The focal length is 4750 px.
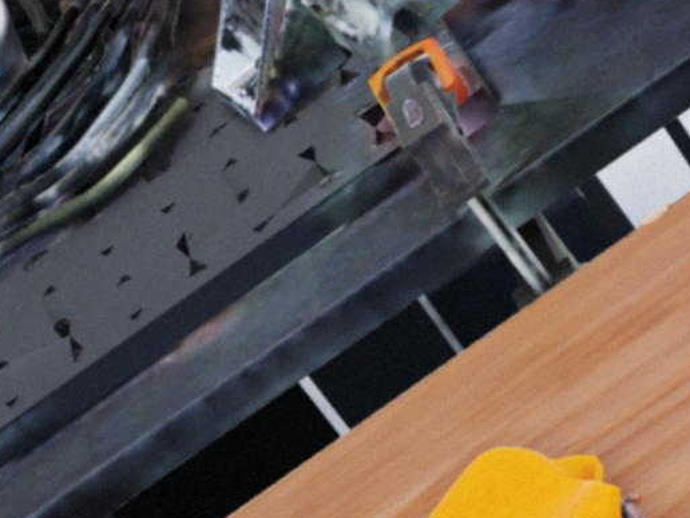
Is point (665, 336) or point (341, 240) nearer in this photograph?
point (665, 336)

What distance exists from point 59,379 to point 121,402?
0.94 inches

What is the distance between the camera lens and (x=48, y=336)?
5.313ft

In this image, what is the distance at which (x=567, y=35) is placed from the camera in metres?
1.59

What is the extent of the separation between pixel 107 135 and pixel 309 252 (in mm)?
113

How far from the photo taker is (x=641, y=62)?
1.55 m

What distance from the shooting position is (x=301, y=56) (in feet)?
5.34

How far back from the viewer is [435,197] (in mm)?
1561

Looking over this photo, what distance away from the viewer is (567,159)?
154.3 cm

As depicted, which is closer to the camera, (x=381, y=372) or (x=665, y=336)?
(x=665, y=336)

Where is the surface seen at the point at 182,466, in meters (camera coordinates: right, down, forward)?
(-0.057, 0.072, 1.654)

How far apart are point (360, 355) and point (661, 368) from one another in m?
1.05

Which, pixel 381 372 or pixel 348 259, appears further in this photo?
pixel 381 372

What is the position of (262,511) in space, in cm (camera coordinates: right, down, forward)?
(-2.5, 7.8, 147.3)

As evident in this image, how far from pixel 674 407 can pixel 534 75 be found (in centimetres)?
22.1

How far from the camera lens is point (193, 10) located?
173.4 cm

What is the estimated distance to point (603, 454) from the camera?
1.39 metres

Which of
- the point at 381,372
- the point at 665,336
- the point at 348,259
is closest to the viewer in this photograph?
the point at 665,336

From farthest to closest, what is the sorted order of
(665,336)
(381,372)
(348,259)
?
(381,372) > (348,259) > (665,336)

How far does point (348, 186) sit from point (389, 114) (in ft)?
0.20

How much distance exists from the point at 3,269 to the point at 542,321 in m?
0.27

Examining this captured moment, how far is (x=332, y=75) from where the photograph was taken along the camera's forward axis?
1.64 m

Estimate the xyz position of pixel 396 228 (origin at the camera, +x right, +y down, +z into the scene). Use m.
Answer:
(0.017, -0.010, 1.560)
